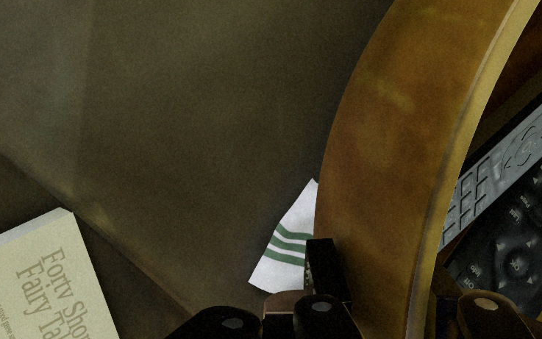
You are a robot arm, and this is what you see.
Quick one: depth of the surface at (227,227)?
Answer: around 51.7 centimetres
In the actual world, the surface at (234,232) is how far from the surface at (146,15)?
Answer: around 19.1 centimetres
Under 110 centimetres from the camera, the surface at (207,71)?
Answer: yes
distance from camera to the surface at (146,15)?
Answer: around 44.0 centimetres
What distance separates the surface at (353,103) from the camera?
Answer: around 17.6 centimetres
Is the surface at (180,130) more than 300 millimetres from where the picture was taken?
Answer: yes
